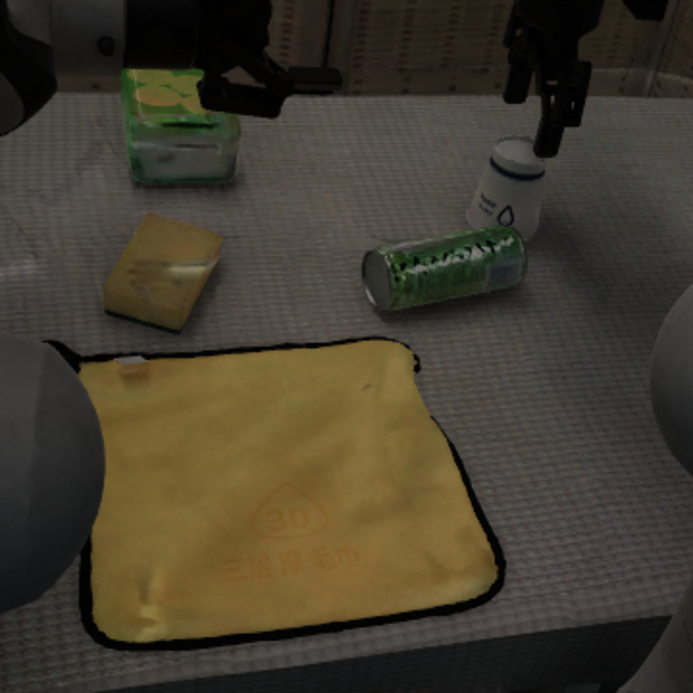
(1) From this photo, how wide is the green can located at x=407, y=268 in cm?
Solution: 5.5 centimetres
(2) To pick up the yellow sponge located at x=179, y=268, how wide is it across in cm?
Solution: 7.3 centimetres
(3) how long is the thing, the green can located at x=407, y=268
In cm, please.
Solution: 14.9 centimetres
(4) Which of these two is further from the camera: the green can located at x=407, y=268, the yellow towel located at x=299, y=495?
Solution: The green can
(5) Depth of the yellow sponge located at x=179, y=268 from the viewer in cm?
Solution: 108.4 centimetres
